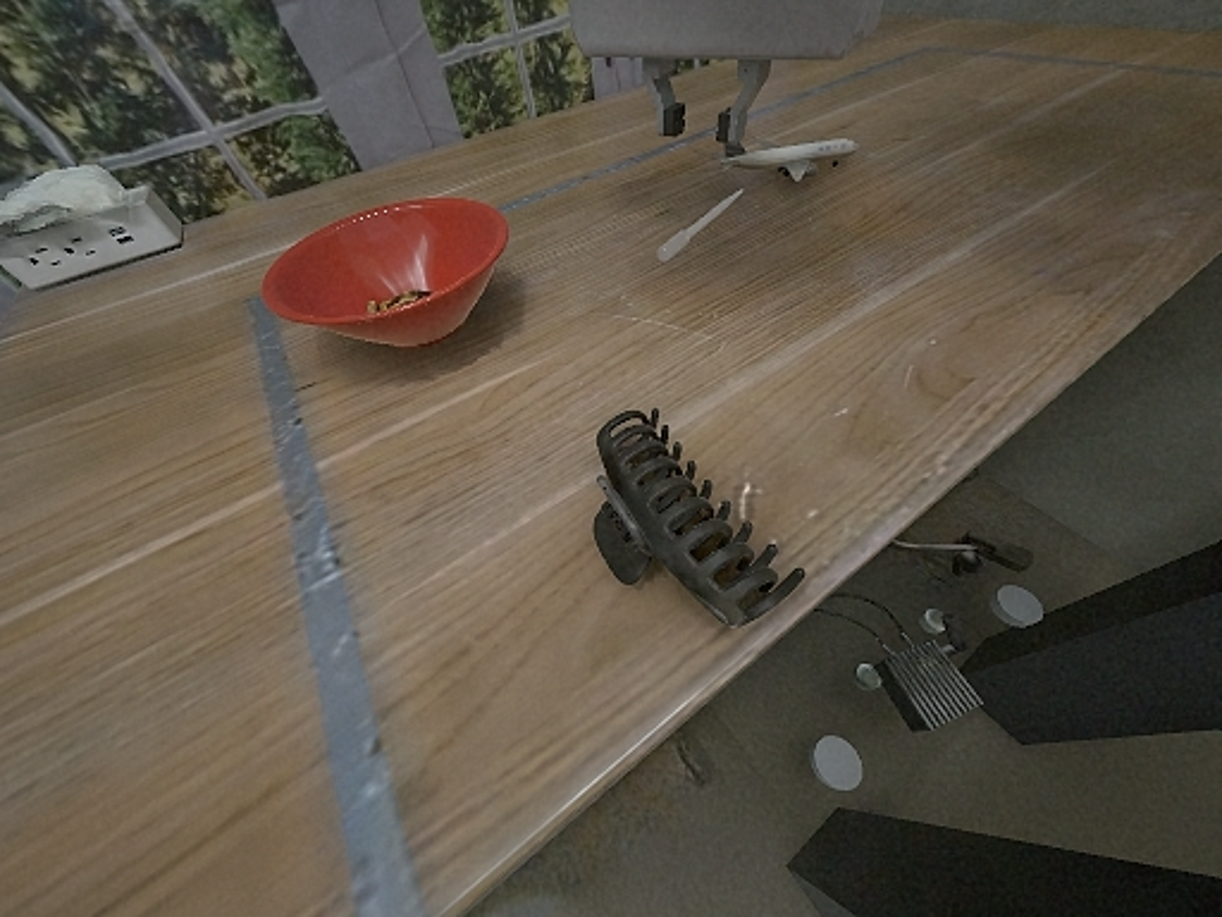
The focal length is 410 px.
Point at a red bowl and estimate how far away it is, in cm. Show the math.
Pixel: (306, 287)
Opposite edges: (265, 273), (491, 273)
Span in pixels = 491 - 265 = 226 px
Actual span ≈ 15.5 cm
Distance = focal length × actual span / span in pixels = 410 × 15.5 / 226 = 28.1 cm
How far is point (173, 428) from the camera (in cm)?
27.8
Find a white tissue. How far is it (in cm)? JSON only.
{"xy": [101, 185], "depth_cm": 40.9}
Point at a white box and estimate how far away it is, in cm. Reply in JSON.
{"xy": [130, 239], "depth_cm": 43.7}
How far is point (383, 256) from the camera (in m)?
0.332
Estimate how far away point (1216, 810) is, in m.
0.729
